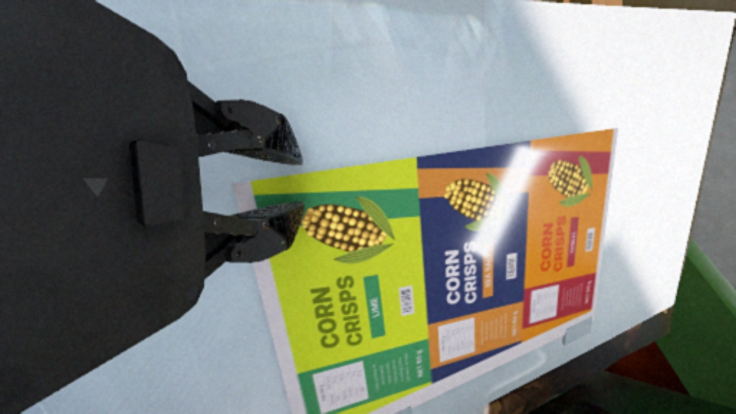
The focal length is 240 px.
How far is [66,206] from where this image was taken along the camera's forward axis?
4.7 cm

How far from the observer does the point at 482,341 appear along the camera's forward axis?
320mm

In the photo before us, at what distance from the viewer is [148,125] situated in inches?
2.41

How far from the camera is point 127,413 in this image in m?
0.20

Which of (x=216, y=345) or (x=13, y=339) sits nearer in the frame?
(x=13, y=339)

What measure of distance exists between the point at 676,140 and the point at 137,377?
2.467 feet

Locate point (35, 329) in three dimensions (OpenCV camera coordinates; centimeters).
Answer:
(-6.0, 2.2, 4.3)

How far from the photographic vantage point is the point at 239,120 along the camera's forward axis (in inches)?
4.47

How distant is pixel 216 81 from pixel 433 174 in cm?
20.2

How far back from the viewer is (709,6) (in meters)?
0.35

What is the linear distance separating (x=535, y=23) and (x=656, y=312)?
60.8 cm

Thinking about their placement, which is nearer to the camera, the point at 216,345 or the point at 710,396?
the point at 216,345

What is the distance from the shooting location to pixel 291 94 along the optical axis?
0.632 feet

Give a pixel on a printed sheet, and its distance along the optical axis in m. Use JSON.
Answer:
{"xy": [525, 258], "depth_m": 0.314}

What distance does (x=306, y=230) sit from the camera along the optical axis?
21.6 cm

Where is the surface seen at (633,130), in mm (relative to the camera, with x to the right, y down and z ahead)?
(381, -111, 341)

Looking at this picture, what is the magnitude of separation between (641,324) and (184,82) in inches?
30.28

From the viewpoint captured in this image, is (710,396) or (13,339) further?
(710,396)
